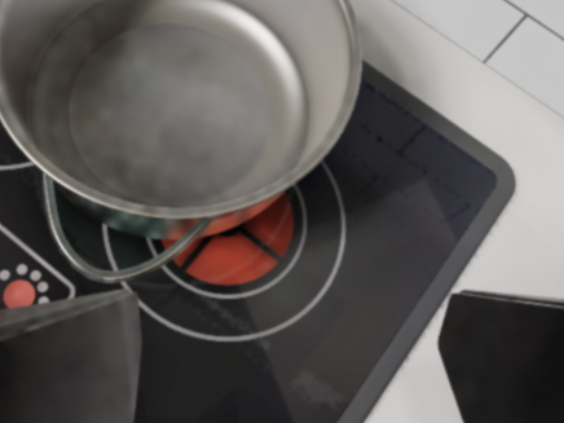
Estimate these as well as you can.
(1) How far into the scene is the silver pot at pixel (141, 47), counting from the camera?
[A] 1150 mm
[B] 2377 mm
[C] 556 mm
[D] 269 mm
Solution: [D]
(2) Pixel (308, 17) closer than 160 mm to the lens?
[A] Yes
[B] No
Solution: [B]
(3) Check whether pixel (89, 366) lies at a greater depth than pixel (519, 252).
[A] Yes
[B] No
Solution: [B]
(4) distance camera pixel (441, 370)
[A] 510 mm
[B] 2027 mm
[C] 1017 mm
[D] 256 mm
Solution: [D]
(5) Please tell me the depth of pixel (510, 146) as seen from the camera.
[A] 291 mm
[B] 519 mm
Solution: [A]
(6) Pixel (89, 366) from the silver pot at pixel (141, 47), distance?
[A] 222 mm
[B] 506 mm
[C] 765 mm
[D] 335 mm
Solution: [A]
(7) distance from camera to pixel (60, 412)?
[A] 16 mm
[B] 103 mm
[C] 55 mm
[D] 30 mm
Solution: [C]
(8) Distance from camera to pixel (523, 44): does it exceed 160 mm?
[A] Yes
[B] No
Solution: [A]
